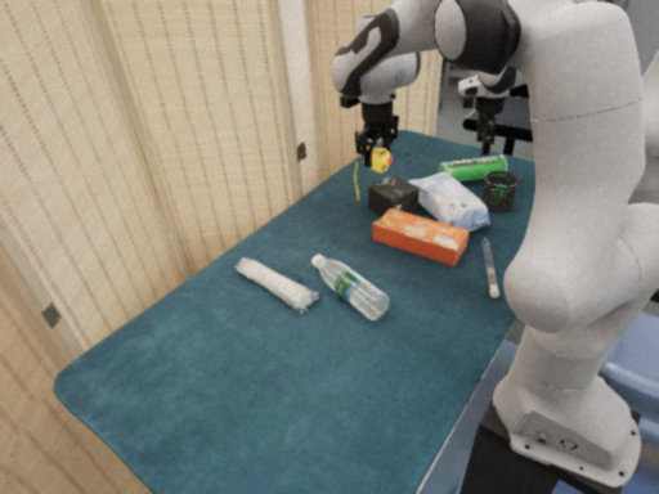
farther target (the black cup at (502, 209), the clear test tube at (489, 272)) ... the black cup
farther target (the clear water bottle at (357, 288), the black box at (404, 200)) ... the black box
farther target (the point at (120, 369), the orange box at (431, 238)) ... the orange box at (431, 238)
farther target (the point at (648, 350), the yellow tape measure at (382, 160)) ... the yellow tape measure at (382, 160)
